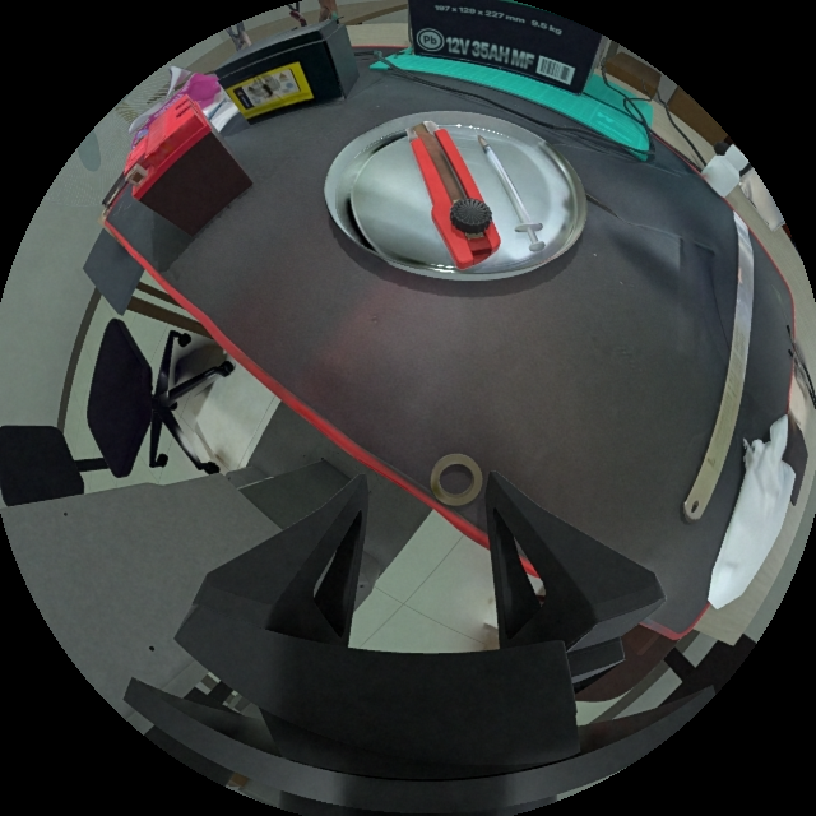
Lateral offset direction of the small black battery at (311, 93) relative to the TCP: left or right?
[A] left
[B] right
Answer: A
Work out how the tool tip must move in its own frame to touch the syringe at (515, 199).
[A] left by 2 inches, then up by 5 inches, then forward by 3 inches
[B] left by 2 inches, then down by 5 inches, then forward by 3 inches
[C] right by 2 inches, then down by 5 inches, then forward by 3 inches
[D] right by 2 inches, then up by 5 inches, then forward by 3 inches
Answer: D
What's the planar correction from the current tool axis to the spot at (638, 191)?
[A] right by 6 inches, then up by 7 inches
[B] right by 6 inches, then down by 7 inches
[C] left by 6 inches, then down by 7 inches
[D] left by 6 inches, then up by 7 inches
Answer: A
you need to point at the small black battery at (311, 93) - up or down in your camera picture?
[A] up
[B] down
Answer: A
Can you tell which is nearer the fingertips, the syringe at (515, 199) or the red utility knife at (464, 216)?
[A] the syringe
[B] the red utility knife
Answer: B
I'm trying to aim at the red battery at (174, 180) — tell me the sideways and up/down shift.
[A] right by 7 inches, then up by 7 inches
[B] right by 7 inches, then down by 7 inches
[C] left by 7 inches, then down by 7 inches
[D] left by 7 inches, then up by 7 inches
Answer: D
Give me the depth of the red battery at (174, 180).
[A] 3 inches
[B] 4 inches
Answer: B
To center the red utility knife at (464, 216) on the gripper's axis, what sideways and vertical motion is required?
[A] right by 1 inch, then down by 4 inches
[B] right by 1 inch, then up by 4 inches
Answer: B
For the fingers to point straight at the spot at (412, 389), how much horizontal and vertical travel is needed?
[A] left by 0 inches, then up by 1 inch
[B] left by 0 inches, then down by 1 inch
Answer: A
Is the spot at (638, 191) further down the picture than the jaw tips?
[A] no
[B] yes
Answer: A
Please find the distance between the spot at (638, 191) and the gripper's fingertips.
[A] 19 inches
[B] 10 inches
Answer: B
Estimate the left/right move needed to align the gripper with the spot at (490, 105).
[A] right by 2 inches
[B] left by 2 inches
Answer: A
